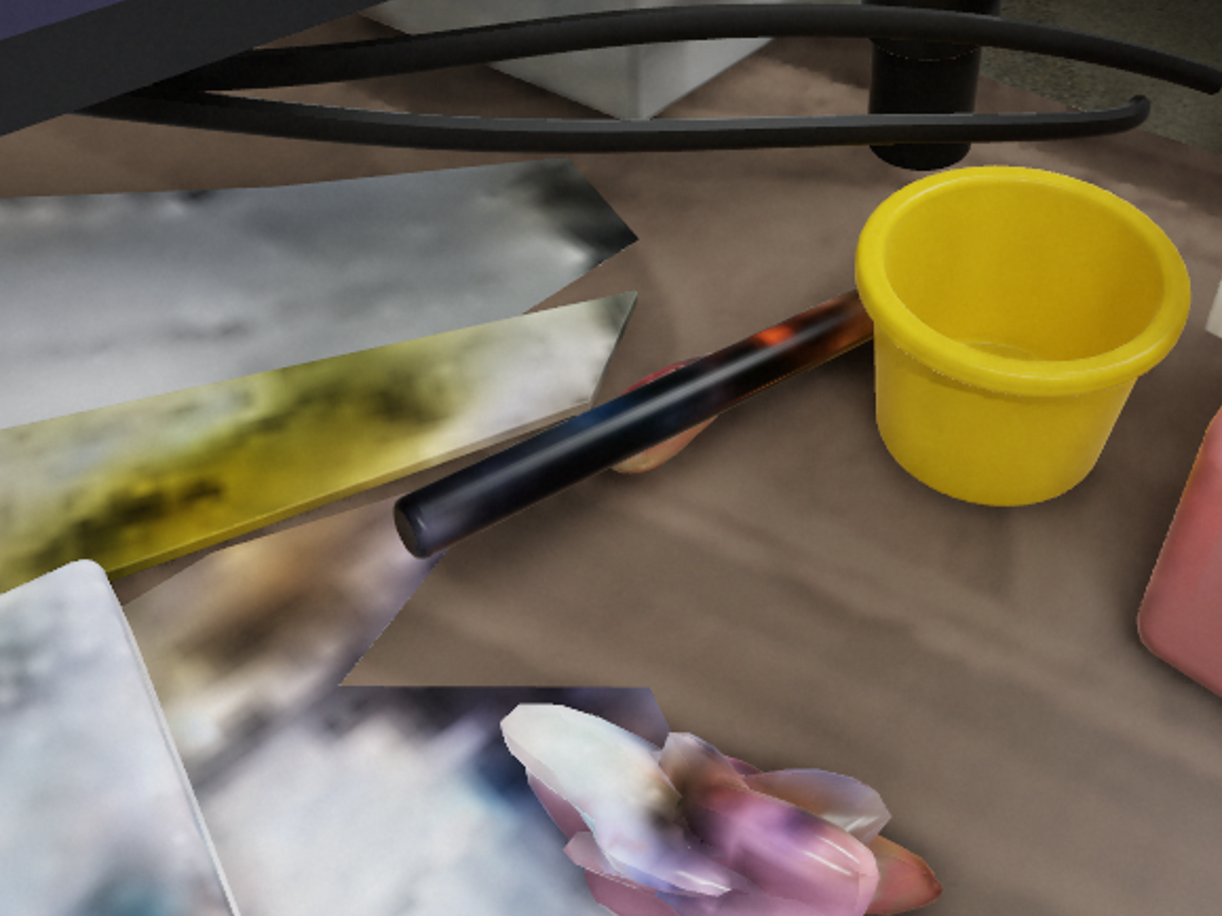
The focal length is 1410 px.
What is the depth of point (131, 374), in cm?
38.6
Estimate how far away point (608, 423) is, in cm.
33.6
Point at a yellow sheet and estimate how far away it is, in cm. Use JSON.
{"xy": [279, 431], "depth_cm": 36.6}
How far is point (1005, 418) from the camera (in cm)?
33.2
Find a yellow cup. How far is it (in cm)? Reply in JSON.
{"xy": [1035, 273], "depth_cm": 38.3}
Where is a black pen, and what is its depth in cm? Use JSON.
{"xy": [446, 511], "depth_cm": 31.0}
